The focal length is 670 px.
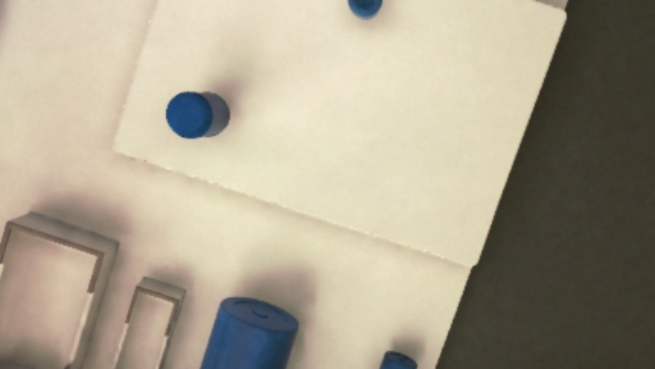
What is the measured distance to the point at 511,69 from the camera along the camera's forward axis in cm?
25.5

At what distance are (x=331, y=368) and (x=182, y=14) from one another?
0.156m

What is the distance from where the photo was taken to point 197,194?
10.86 inches

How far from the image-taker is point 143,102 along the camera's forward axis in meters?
0.258

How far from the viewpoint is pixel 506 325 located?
28.8cm

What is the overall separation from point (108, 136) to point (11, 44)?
0.052 metres

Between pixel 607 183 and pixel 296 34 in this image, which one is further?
pixel 607 183

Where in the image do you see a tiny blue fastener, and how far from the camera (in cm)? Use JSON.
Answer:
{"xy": [369, 6], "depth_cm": 24.4}

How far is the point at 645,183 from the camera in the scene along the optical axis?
28.0 cm

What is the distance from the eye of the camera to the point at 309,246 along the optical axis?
0.912 feet

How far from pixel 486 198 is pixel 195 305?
0.420ft

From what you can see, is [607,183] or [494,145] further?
[607,183]

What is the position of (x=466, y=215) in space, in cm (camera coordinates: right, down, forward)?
(5.5, 1.2, 26.2)

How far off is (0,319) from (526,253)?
21.9 centimetres

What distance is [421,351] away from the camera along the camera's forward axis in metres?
0.283

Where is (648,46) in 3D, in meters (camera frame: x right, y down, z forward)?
(0.134, -0.058, 0.274)

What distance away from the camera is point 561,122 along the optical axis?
0.278 metres

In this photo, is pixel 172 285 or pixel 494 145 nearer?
pixel 494 145
